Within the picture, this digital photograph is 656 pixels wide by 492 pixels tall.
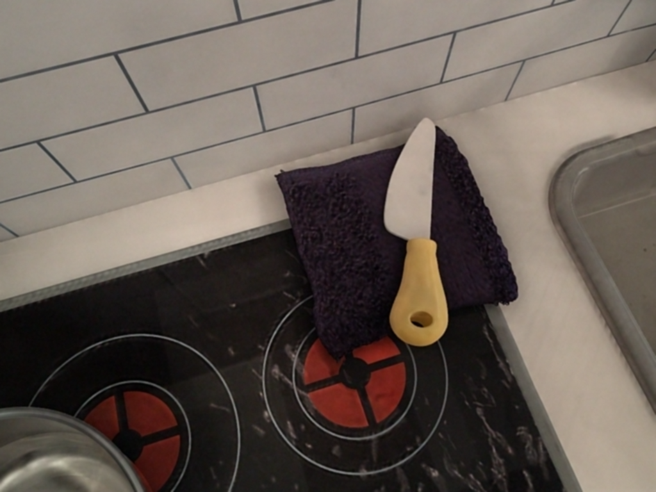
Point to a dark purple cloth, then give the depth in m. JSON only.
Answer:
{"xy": [354, 233], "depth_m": 0.264}

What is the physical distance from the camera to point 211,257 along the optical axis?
27.7cm

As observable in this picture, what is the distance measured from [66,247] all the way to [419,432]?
8.34 inches

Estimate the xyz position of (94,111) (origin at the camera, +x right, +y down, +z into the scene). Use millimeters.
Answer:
(-100, -58, 219)

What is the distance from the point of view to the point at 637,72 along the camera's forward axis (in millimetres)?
325

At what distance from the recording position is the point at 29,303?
10.55 inches

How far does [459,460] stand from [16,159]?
245mm

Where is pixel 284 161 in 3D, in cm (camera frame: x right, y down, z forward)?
(-2.6, -5.0, 30.2)

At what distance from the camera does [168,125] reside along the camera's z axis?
0.241 m

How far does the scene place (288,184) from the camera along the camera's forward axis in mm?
278

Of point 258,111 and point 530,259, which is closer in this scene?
point 258,111

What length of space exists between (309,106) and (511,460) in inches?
7.76

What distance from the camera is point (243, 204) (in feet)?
0.961

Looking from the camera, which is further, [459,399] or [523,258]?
[523,258]

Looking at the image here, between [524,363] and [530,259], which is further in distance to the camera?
[530,259]

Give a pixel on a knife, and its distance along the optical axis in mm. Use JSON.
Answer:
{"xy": [416, 198], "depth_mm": 269}

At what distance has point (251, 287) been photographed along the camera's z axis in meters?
0.270

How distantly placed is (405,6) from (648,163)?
201 millimetres

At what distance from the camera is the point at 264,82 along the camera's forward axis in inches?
9.27
